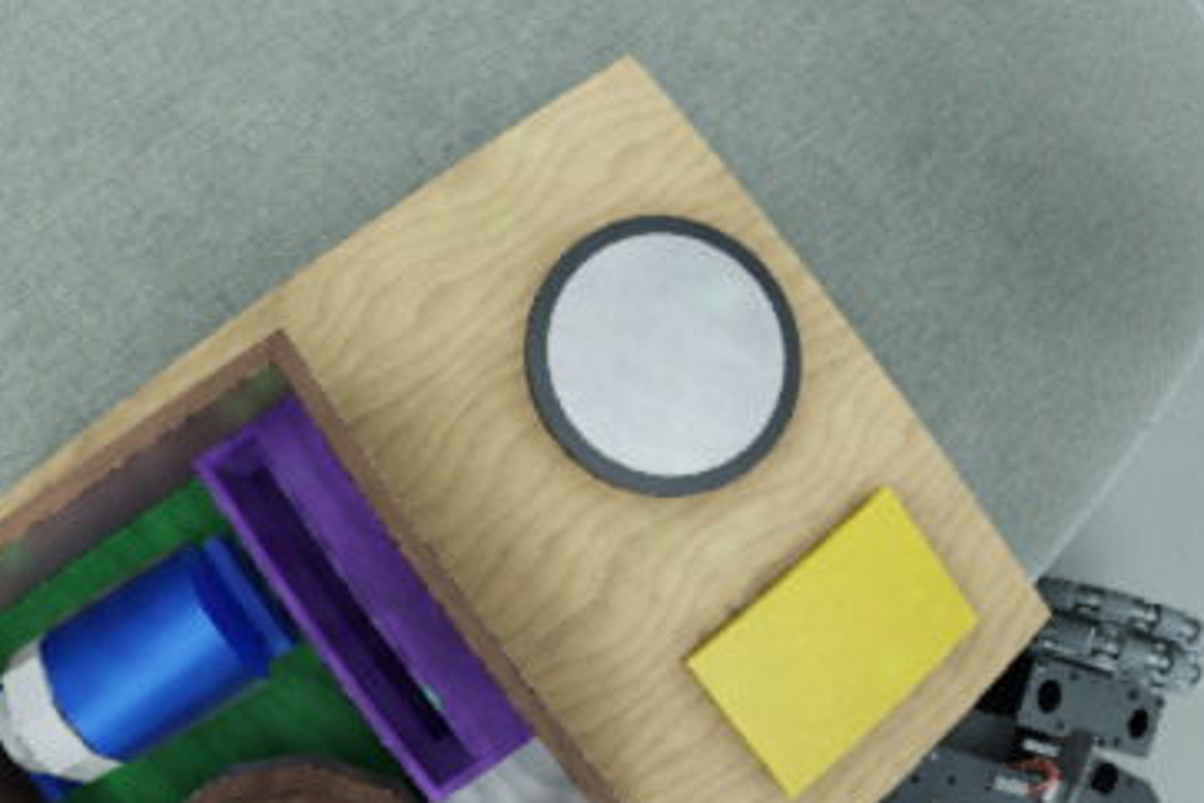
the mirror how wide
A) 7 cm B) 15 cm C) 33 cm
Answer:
A
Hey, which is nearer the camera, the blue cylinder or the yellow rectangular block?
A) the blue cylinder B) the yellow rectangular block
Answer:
A
